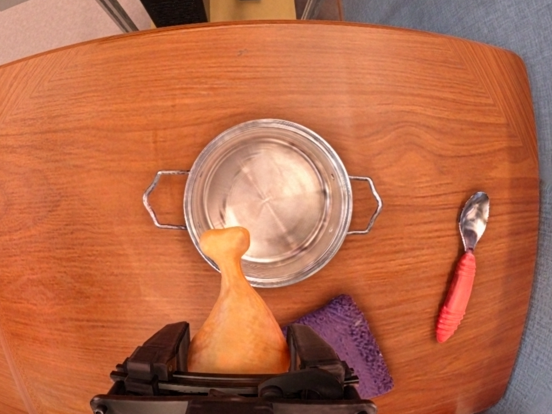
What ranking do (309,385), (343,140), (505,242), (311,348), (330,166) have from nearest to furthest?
(309,385) < (311,348) < (330,166) < (343,140) < (505,242)

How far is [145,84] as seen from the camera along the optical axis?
193mm

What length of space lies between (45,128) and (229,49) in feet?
0.511

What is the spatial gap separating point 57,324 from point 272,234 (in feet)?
0.645

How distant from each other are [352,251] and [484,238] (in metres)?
0.129

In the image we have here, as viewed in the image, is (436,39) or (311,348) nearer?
(311,348)

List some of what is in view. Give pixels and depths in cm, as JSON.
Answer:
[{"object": "silver metal vessel", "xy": [247, 186], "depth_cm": 20.5}, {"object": "spoon", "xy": [475, 207], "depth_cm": 22.3}]

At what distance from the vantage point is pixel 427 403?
0.242 m

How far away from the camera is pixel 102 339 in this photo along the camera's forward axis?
0.677ft

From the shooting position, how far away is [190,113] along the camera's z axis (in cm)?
19.9

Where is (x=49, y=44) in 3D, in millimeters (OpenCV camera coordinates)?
(-745, -536, 726)

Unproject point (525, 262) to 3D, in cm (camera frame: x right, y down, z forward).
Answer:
(25.2, 5.9, 23.9)

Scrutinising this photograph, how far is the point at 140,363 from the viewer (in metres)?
0.098

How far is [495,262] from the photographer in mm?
234

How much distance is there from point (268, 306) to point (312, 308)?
32 millimetres

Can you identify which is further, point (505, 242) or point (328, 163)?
point (505, 242)

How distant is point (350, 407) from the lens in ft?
0.293

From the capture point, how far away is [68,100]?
0.188m
